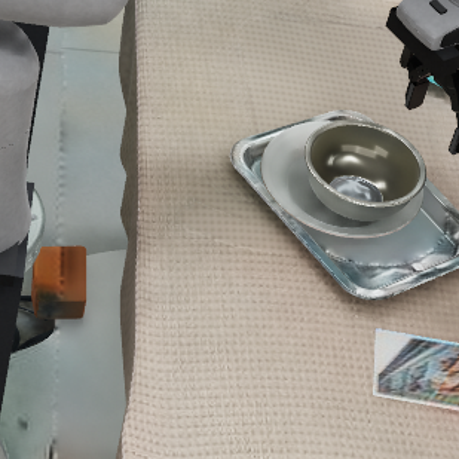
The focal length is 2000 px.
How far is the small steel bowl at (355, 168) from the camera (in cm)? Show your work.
Real span ≈ 13.5 cm
Opposite edges: (307, 170), (426, 170)
Apparent span = 426 - 307 = 119 px
Distance from the camera = focal length × real span / apparent span = 2000 × 13.5 / 119 = 226.9 cm
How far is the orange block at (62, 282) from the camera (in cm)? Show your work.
Real span ≈ 8.0 cm
Opposite edges: (31, 282), (85, 282)
Apparent span = 85 - 31 = 54 px
Distance from the camera = focal length × real span / apparent span = 2000 × 8.0 / 54 = 296.3 cm
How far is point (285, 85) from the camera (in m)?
2.338
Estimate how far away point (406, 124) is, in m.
2.332
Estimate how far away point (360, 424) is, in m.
1.972
